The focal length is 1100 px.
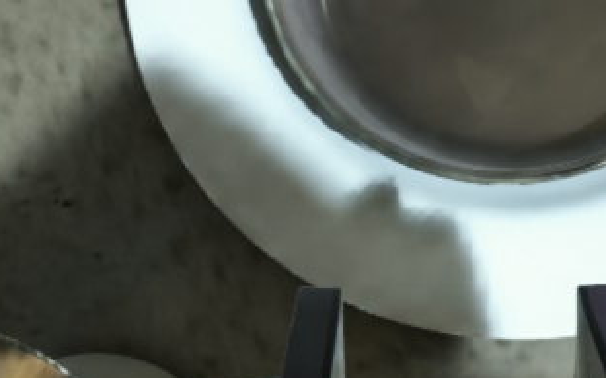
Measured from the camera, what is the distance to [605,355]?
0.15 meters

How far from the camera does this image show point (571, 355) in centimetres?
28.8

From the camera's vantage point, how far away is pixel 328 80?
29.2 cm

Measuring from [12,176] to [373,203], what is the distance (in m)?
0.12

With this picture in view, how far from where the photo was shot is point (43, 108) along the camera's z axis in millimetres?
344

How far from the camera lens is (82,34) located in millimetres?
343

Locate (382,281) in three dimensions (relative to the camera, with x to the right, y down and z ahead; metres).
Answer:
(0.021, 0.024, 0.285)

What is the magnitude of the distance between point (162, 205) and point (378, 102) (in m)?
0.07

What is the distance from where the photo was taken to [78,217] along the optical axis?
337mm

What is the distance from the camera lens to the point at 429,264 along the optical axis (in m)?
0.28

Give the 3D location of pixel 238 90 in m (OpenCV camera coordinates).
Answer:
(-0.017, -0.027, 0.306)

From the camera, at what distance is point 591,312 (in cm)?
16.3

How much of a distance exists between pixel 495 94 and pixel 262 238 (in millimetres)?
74

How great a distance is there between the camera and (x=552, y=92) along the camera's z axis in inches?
11.41

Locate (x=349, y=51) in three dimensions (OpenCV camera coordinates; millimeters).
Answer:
(13, -38, 308)
